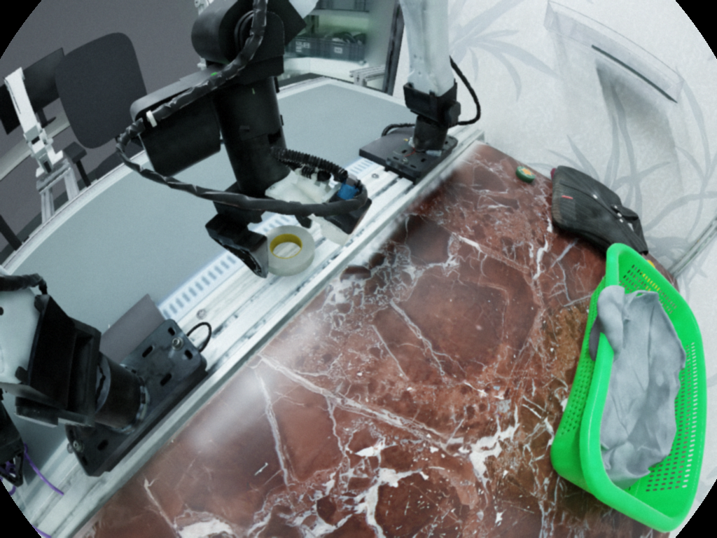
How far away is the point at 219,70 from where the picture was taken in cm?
17.5

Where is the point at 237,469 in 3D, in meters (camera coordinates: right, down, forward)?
(-0.113, 0.187, 0.204)

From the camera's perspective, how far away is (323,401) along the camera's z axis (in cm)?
25.7

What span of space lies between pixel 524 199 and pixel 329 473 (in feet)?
1.85

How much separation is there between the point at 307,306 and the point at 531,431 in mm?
296

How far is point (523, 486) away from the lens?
20.3 cm

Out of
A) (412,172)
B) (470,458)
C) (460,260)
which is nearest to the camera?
(470,458)

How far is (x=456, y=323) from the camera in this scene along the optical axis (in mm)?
322

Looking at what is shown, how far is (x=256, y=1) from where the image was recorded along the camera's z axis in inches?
4.55

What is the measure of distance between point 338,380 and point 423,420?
0.10 meters

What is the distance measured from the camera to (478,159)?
0.58 metres

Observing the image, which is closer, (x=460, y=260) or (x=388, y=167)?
(x=460, y=260)

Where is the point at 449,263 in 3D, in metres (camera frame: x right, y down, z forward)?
(0.125, -0.008, 0.378)

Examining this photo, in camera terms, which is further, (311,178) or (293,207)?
(311,178)

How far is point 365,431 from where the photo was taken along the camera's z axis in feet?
0.79

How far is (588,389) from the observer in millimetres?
215

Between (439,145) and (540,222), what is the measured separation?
9.55 inches
